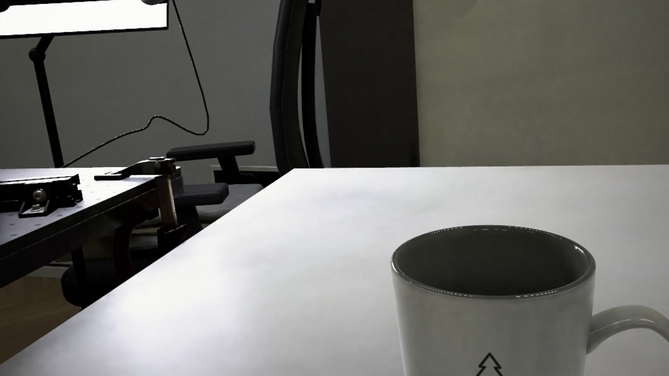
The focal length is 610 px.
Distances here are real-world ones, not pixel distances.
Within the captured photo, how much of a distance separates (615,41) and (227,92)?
4.339ft

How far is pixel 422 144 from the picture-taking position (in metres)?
2.091

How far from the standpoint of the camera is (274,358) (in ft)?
1.452

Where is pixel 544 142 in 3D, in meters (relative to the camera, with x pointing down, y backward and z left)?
(-0.147, -1.965, -0.682)

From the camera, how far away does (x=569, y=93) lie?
190.4 centimetres

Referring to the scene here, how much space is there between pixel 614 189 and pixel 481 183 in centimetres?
17.4

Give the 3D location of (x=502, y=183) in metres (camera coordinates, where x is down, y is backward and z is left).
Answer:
(-0.007, -0.864, -0.239)

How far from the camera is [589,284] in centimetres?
23.4

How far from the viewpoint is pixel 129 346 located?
0.476 metres

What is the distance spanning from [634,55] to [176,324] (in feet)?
5.738

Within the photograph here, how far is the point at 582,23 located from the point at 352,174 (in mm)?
1220

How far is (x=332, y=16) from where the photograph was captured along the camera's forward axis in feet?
6.755

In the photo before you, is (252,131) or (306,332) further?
(252,131)

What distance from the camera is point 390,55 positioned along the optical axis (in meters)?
2.031

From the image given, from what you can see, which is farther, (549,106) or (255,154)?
(255,154)

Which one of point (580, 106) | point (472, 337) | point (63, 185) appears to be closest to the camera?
point (472, 337)

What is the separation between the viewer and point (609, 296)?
1.626 feet
